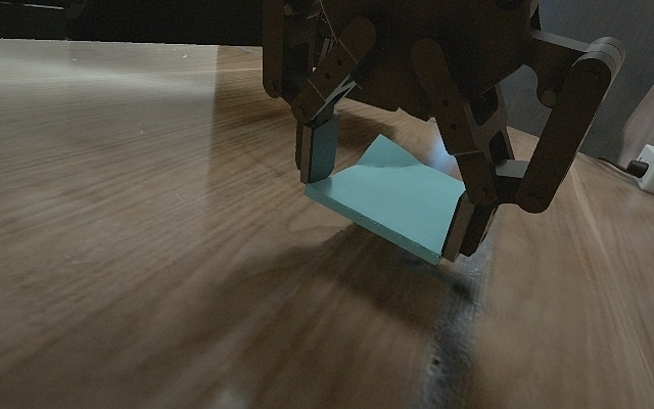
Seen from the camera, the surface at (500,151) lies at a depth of 19.1 cm.
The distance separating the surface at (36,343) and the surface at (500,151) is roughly 18.2 cm.
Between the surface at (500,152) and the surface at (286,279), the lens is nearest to the surface at (500,152).
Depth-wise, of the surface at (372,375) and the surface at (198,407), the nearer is the surface at (198,407).
